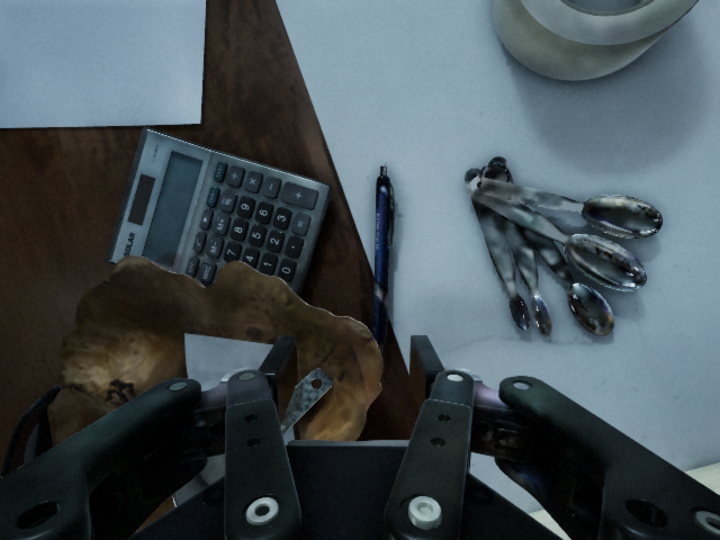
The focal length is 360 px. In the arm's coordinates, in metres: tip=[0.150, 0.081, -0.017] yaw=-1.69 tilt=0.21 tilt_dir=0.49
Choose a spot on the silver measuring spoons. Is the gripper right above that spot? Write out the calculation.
Silver measuring spoons: pixel (533, 228)
Spot straight below the gripper: (365, 334)
Error right in the image ≈ 0.108 m
Error up in the image ≈ 0.066 m
Image right, in the arm's axes = (cos(yaw), sin(yaw)) = (cos(-1.69), sin(-1.69)) = (-0.119, -0.993)
Image up, in the arm's axes = (-sin(yaw), cos(yaw)) = (0.993, -0.119)
Move = error right · image right + error up · image up = 0.108 · (-0.119, -0.993) + 0.066 · (0.993, -0.119) = (0.053, -0.115) m
Target = tip + move = (0.150, 0.081) + (0.053, -0.115) = (0.203, -0.034) m
Distance to move = √(0.053² + (-0.115)²) = 0.127 m
Lined up (within 0.02 m)? 0.127 ≥ 0.02, so no
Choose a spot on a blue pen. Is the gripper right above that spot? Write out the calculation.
Blue pen: pixel (381, 281)
Spot straight below the gripper: (365, 334)
Error right in the image ≈ 0.007 m
Error up in the image ≈ 0.030 m
Image right, in the arm's axes = (cos(yaw), sin(yaw)) = (cos(-1.69), sin(-1.69)) = (-0.119, -0.993)
Image up, in the arm's axes = (-sin(yaw), cos(yaw)) = (0.993, -0.119)
Move = error right · image right + error up · image up = 0.007 · (-0.119, -0.993) + 0.030 · (0.993, -0.119) = (0.029, -0.011) m
Target = tip + move = (0.150, 0.081) + (0.029, -0.011) = (0.179, 0.070) m
Distance to move = √(0.029² + (-0.011)²) = 0.031 m
Lined up (within 0.02 m)? 0.031 ≥ 0.02, so no
